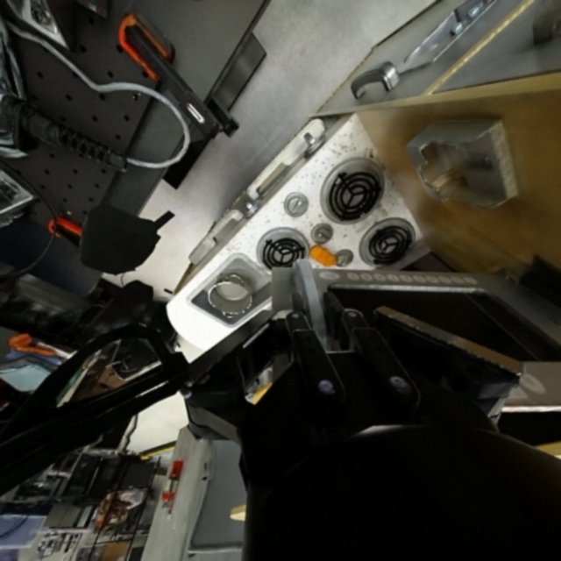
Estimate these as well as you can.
The physical width of the silver metal pot at (x=228, y=287) comes out to 13.4 centimeters.
The grey cable at (x=5, y=87) lies at roughly 20.3 centimeters from the camera.
The 3D distance between the silver metal pot at (x=228, y=287) and the grey cable at (x=5, y=87) comes to 52.5 centimeters.
From the viewpoint of this photo, the silver metal pot at (x=228, y=287) is 67.1 centimeters away.
